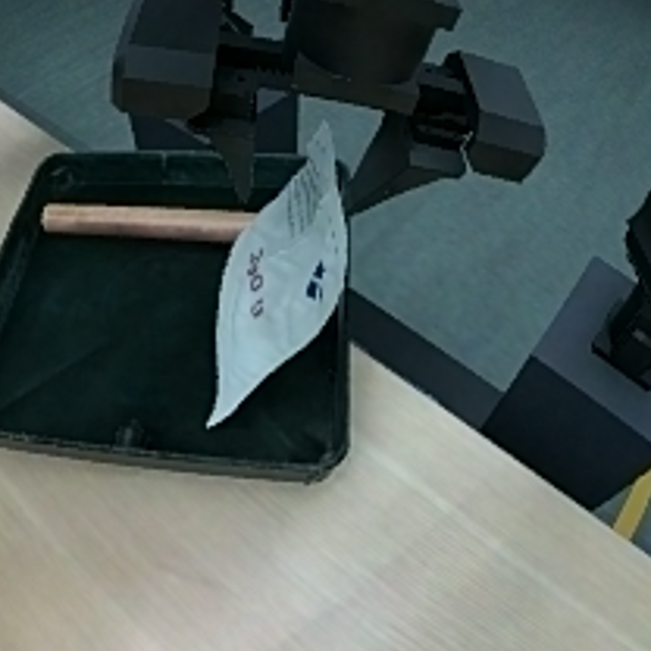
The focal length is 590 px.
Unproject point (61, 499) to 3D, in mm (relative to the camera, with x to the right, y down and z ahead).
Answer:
(-171, 117, 352)

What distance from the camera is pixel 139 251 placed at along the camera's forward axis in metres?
0.470

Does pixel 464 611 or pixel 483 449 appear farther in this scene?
pixel 483 449

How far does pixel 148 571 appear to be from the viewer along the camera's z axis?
333mm

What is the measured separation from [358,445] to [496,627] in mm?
152

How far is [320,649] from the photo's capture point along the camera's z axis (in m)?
0.316

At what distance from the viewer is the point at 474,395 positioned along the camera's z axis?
3.848 feet

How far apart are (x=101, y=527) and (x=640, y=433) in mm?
392

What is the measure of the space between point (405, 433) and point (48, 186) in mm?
377

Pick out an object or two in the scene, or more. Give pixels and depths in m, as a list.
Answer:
- white packet [270,311]: 0.320 m
- wooden rolling pin [54,214]: 0.455 m

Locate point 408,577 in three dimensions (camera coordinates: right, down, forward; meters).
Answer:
(0.054, 0.155, 0.344)

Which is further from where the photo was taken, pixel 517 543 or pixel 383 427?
pixel 383 427

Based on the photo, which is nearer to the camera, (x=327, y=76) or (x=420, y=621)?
(x=327, y=76)

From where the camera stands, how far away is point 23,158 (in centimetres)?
53.8

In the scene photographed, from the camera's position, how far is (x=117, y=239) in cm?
47.6

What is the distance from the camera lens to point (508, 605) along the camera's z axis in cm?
33.6

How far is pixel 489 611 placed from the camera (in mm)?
334

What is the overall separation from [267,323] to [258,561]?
148 millimetres
